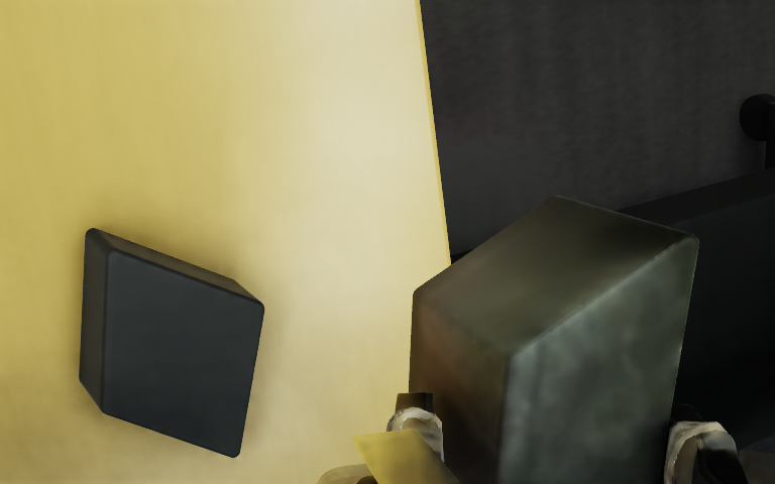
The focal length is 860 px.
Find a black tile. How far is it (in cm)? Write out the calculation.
Pixel: (153, 325)
Opposite edges: (81, 314), (253, 374)
Span in pixels = √((253 − 81)² + (374 − 314)²) = 182 px
Real span ≈ 4.9 cm
Depth = focal length × real span ÷ span in pixels = 860 × 4.9 ÷ 182 = 23.2 cm
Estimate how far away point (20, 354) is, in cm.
23.1
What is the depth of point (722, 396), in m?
1.244
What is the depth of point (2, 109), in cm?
21.3
